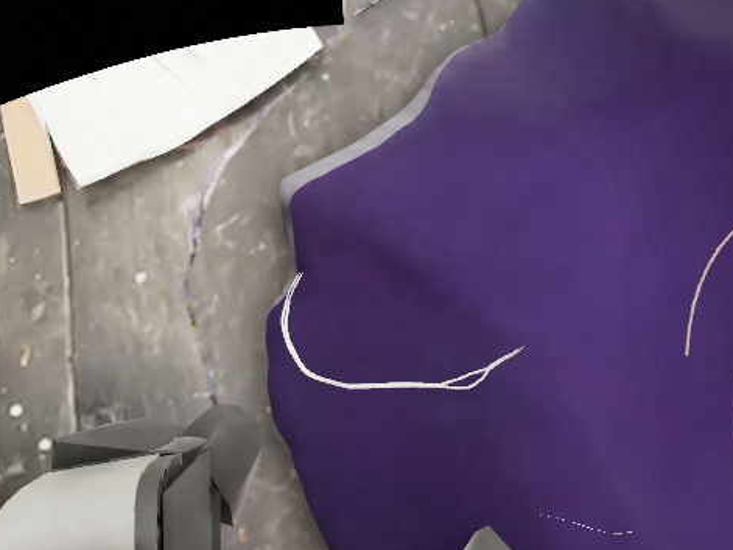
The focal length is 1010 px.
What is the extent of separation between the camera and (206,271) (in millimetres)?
225

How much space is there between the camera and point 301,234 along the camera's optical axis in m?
0.217

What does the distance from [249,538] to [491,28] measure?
0.126m

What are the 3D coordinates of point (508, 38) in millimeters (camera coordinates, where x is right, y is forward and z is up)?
(32, 227, 53)

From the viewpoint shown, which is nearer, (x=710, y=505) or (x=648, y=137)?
(x=710, y=505)

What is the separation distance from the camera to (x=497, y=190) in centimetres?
21.1

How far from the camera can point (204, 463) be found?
13.0 cm

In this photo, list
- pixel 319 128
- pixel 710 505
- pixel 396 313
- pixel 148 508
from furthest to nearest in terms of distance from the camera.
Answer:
pixel 319 128, pixel 396 313, pixel 710 505, pixel 148 508

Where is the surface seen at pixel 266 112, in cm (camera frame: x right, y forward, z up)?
(-2.3, 23.6, 3.8)

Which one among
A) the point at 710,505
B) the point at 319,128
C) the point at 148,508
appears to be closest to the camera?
the point at 148,508

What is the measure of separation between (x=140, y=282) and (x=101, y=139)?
36 millimetres

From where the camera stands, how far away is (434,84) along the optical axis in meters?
0.225

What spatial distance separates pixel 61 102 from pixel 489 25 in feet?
0.337

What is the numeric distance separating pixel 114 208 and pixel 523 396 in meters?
0.105

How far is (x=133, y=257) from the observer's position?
22.9 cm

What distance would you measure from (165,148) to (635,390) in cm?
11.7

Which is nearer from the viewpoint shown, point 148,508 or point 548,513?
point 148,508

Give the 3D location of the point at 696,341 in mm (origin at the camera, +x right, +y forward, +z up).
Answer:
(64, 194, -13)

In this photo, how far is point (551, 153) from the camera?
21.2 centimetres

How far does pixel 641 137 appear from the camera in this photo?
210 mm

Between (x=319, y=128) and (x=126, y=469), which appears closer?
(x=126, y=469)

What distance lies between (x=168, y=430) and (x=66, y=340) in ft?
0.339

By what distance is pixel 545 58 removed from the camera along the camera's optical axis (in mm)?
223
